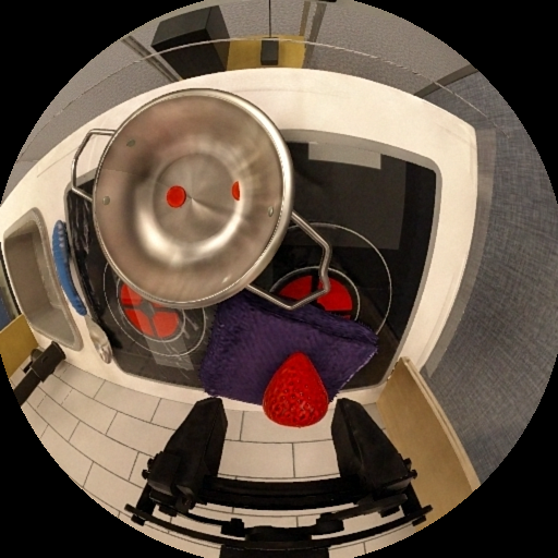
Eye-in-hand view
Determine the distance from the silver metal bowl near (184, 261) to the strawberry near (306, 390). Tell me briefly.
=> 95 mm or so.
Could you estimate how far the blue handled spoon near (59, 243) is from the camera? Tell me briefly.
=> About 86 mm from the camera.
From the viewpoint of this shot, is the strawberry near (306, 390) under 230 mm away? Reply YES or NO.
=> YES
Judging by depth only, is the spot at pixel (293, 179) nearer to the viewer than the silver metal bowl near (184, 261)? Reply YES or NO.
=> YES
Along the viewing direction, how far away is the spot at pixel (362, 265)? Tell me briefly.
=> Somewhere near 108 mm.
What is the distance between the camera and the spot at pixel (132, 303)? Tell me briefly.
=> It's 117 mm away.
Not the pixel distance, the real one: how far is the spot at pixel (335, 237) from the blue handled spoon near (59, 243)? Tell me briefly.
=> I'd say 206 mm.
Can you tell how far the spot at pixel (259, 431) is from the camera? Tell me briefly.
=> Roughly 152 mm from the viewpoint.
